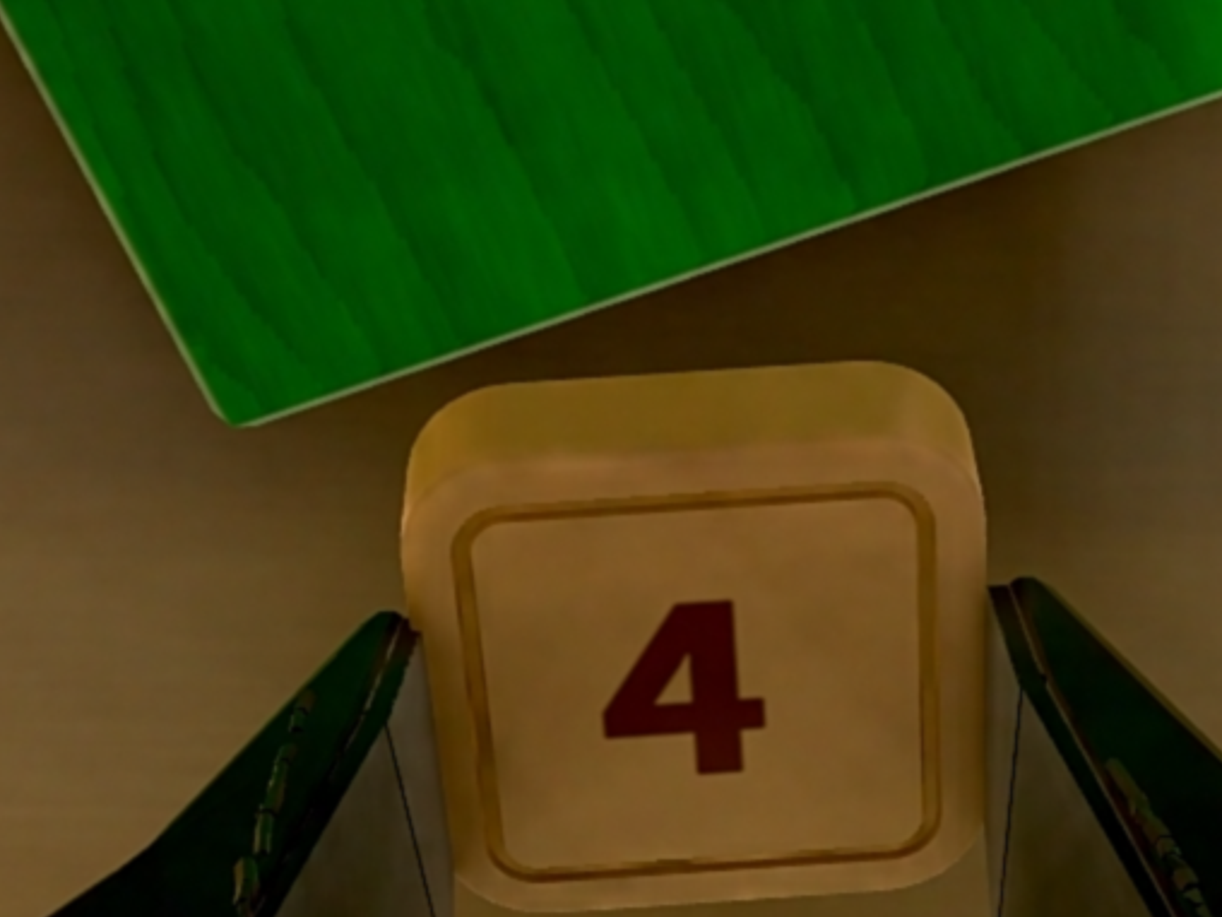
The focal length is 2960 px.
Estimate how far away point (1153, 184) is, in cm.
21.7
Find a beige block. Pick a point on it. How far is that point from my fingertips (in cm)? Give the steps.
Where the fingertips would meet: at (695, 569), depth ≈ 14.5 cm
Beige block: at (807, 542), depth ≈ 14.1 cm
Forward = object depth - fingertip depth = 14.1 - 14.5 = -0.4 cm
Right of the fingertips ≈ 0.5 cm
Down from the fingertips ≈ -0.2 cm
Straight-line distance = √(forward² + right² + down²) = √((-0.4)² + 0.5² + (-0.2)²) = 0.7 cm
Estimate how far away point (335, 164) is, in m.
0.171
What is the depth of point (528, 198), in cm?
17.3
